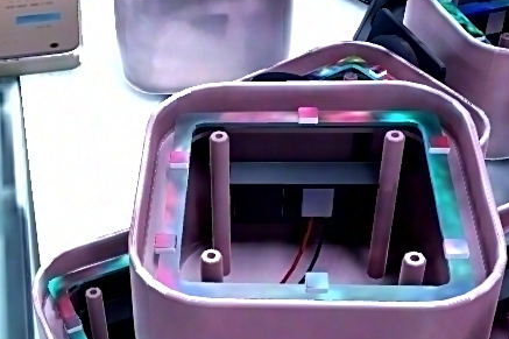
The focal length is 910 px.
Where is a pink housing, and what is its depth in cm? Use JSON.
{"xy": [374, 281], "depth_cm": 26.8}
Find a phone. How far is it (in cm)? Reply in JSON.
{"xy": [19, 23], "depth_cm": 48.5}
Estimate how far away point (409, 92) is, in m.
0.244
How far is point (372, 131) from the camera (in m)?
0.247
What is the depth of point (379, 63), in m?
0.362
